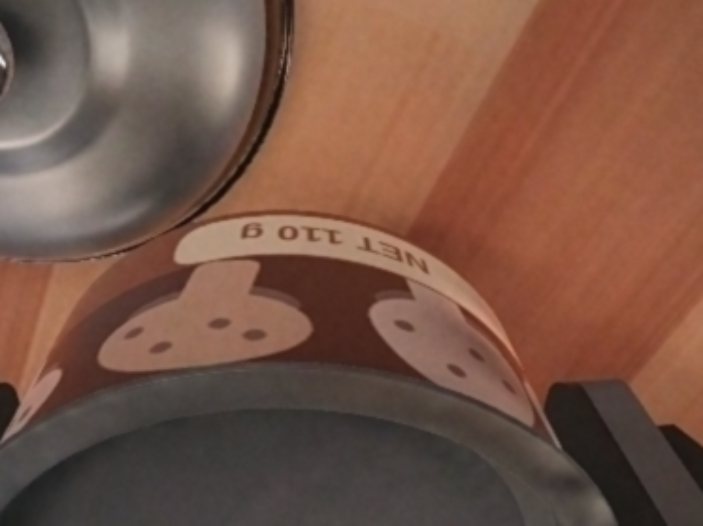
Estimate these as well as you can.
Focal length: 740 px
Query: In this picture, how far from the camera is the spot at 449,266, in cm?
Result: That's 8.6 cm.
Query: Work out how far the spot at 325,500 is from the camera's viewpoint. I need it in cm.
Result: The camera is 7.1 cm from the spot at 325,500.
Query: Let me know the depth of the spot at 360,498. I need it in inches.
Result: Its depth is about 2.8 in.
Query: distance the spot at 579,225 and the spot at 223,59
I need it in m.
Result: Just about 0.071 m.
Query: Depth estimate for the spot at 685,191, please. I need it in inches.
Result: Somewhere near 5.3 in.
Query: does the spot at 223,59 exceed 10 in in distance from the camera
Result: Nope.
